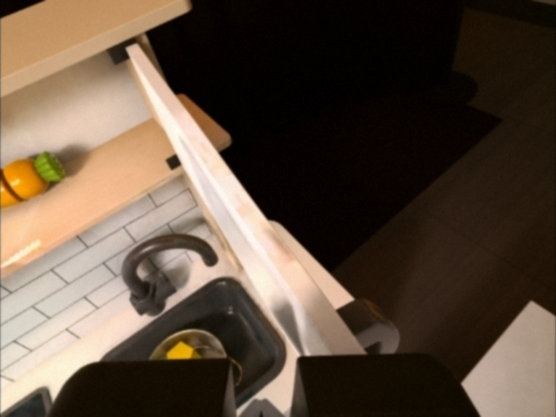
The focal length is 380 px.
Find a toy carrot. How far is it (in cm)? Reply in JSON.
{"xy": [12, 187], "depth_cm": 35.8}
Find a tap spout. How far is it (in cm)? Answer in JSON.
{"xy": [206, 257], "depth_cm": 52.6}
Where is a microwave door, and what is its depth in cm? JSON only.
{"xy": [315, 320], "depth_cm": 13.0}
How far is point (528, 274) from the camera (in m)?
1.094
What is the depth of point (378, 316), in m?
0.150
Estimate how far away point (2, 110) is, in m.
0.351
